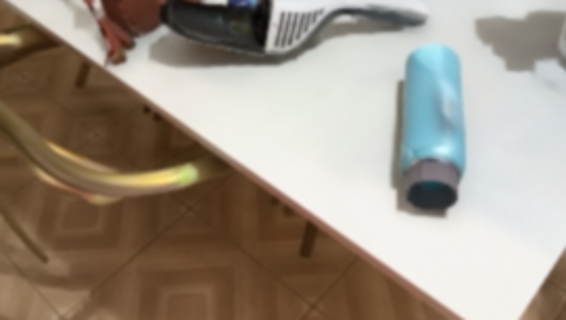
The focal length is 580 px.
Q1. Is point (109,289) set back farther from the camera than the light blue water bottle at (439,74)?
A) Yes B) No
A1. A)

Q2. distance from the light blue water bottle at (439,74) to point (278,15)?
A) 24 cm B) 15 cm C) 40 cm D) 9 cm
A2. A)

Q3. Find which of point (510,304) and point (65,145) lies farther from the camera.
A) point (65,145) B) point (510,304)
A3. A)

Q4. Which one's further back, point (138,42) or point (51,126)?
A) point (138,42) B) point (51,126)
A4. B)

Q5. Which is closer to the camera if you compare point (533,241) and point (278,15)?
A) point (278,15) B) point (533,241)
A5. B)

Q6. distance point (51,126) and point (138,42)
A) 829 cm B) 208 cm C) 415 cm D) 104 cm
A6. D)

